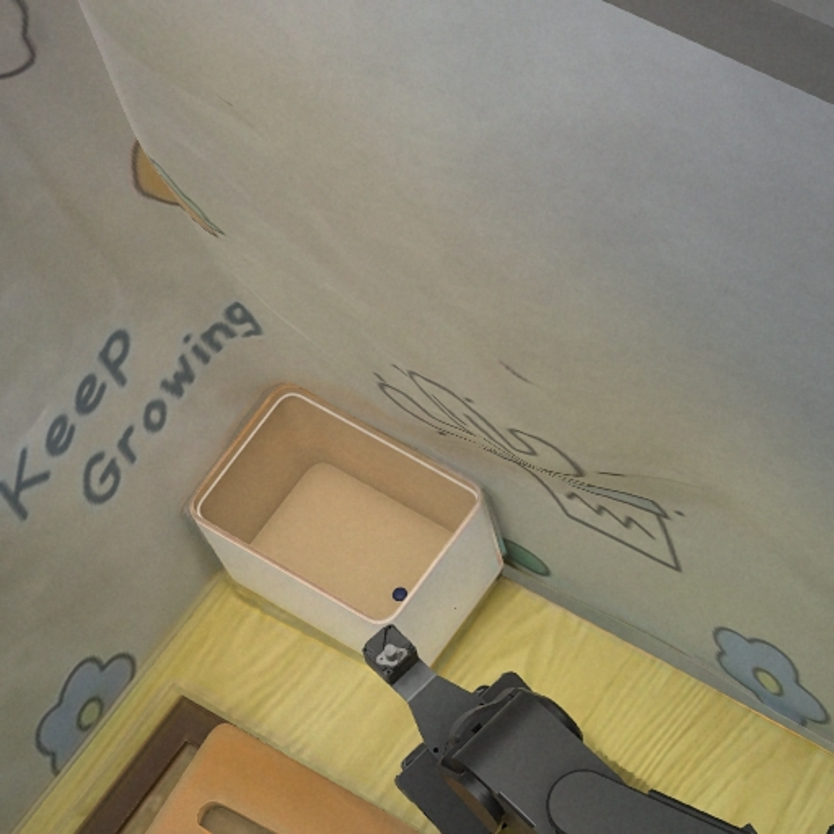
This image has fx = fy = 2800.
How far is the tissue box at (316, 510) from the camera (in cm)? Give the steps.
Real span: about 20.4 cm
Edges: (223, 456), (480, 605)
Apparent span = sqrt((480 - 223)^2 + (605 - 456)^2) = 297 px
Depth = focal length * real span / apparent span = 2800 * 20.4 / 297 = 192.3 cm
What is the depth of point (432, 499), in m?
1.922
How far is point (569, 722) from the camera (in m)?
1.651
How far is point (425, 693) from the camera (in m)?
1.735
